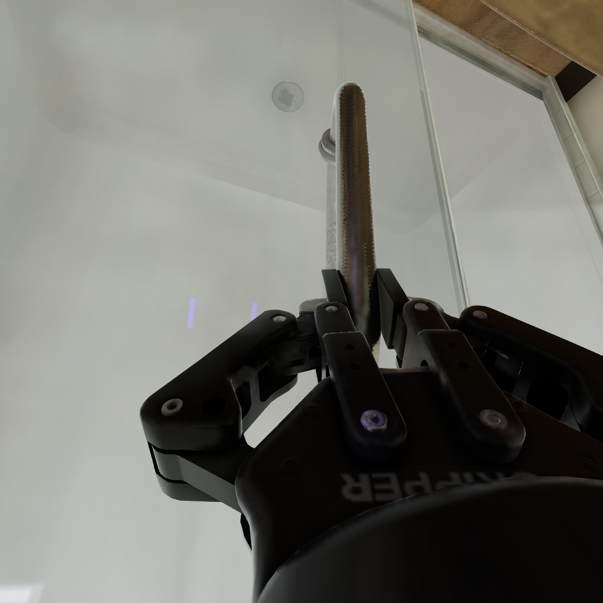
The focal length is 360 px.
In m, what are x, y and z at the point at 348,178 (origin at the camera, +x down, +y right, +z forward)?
(-0.063, 0.024, 0.183)

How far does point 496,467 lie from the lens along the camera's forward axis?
71mm

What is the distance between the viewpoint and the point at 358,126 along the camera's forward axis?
0.200 metres

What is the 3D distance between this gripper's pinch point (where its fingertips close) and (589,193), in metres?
1.116

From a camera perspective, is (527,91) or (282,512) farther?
(527,91)

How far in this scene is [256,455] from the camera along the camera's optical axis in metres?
0.075

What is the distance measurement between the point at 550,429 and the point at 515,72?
1.402m

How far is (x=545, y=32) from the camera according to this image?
0.417 meters

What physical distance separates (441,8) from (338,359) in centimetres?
129.6

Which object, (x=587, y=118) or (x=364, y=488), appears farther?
(x=587, y=118)

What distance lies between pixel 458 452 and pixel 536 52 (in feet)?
4.805

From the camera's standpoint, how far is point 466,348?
9.7cm

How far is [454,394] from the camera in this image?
8.1cm

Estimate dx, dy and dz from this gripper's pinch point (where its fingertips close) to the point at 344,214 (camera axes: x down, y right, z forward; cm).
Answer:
(-3.6, -0.4, 0.3)

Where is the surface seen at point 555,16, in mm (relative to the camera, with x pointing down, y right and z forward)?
(-322, 287, 402)

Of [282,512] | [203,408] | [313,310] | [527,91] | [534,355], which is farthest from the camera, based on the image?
[527,91]

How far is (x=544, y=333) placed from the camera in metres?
0.110

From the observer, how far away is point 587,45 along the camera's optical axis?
16.78 inches

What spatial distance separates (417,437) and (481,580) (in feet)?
0.152

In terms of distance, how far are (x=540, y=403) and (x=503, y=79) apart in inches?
52.37

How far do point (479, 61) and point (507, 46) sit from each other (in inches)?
4.51

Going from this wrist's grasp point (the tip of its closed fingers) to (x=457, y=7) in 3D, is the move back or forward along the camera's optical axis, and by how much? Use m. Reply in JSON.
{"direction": "forward", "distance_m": 0.827}

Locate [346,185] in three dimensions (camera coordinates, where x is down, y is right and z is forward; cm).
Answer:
(-5.9, 2.3, 18.1)

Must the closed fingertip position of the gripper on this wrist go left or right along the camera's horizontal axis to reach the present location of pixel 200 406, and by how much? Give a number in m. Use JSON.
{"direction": "left", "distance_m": 0.048}

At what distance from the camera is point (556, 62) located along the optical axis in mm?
1117

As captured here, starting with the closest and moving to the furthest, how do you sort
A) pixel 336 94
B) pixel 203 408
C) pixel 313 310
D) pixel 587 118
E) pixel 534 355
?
1. pixel 203 408
2. pixel 534 355
3. pixel 313 310
4. pixel 336 94
5. pixel 587 118

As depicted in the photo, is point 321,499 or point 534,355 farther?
point 534,355
